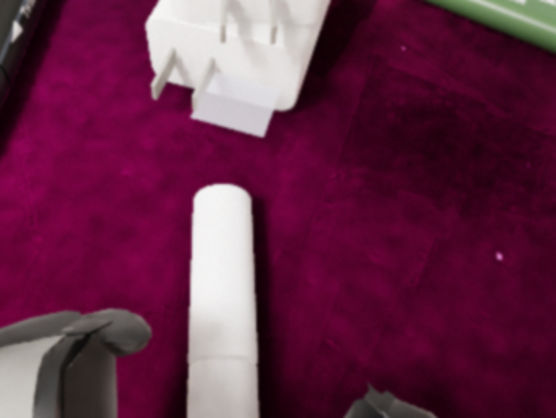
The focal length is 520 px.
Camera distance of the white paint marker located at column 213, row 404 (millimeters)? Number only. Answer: 109
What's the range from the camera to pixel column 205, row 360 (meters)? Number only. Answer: 0.114
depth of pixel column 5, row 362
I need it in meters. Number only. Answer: 0.065
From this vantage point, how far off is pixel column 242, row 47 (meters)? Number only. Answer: 0.145
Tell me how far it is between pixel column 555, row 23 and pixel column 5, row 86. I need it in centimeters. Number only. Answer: 18.0
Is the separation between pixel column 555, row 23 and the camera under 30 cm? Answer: yes
